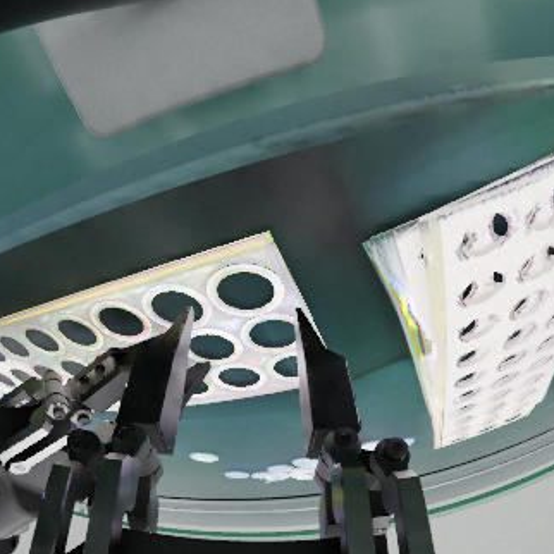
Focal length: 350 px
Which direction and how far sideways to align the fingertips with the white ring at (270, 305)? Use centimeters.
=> right: 1.2 cm
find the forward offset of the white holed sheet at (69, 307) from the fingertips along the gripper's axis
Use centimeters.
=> 1.5 cm
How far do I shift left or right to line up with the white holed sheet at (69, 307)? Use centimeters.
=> left: 9.1 cm
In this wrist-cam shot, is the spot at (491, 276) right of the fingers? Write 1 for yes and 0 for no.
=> 1
